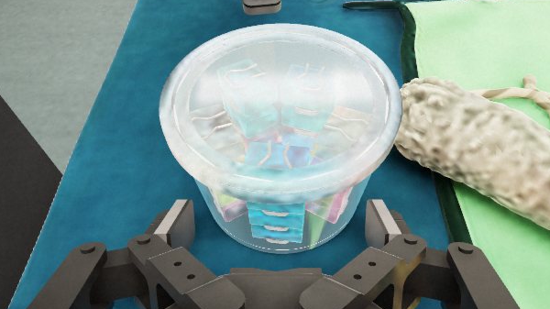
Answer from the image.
Measured left/right from the fingertips, the rope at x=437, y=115 sits 8 cm to the right.
The gap between the jaw tips and the surface at x=531, y=27 is about 27 cm.
The gripper's vertical error to the rope, expressed in its own frame, is 5 cm up.
